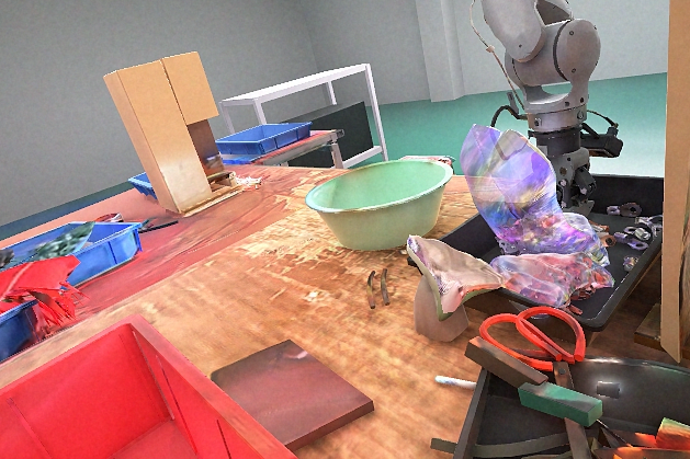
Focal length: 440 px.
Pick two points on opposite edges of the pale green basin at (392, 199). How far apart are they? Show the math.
Actual span ≈ 21.4 cm
Opposite edges: (323, 220), (444, 190)
Apparent span = √((444 − 323)² + (220 − 190)²) = 125 px
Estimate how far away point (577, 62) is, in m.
0.543
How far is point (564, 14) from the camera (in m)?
0.609
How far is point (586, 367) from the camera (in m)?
0.367
